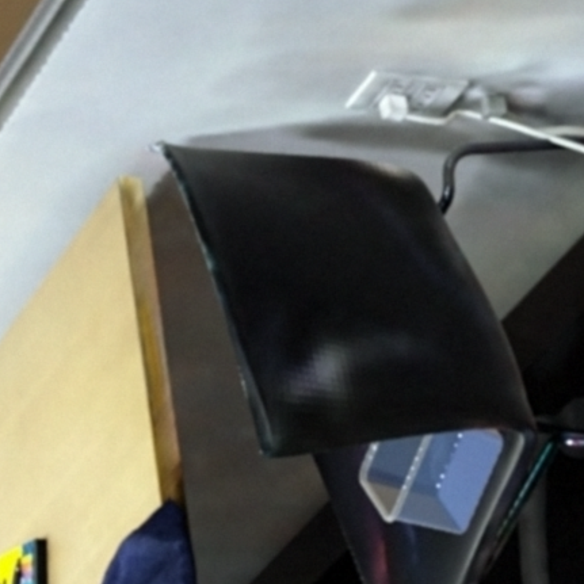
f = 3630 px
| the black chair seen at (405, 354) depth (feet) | 12.0 |
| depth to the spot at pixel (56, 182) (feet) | 13.5 |
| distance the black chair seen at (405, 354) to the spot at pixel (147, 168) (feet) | 1.9 |
